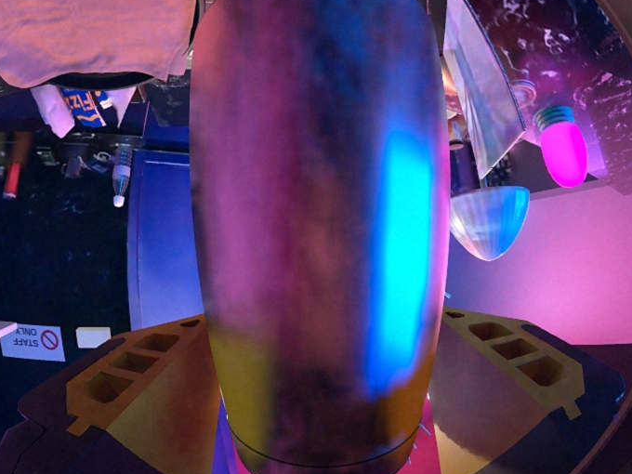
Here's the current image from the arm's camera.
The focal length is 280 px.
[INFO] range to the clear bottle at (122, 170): 99.2 centimeters
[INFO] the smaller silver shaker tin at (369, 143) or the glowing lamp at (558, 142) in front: the smaller silver shaker tin
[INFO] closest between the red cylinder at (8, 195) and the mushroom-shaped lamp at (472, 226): the mushroom-shaped lamp
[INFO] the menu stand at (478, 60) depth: 21.1 centimeters
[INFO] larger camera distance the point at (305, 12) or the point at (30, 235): the point at (30, 235)
